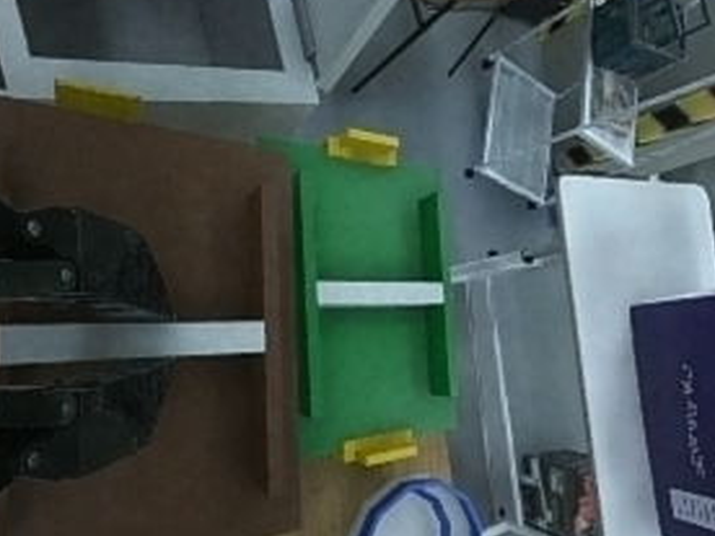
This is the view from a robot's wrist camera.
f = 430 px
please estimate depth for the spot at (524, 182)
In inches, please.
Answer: 73.2 in.
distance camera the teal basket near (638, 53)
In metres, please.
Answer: 1.484 m.
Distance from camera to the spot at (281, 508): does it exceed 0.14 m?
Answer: Yes.
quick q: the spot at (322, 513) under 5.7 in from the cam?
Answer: No.
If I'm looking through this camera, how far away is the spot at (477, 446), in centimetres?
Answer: 159.4 cm.
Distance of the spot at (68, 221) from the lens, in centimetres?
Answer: 11.6 cm.
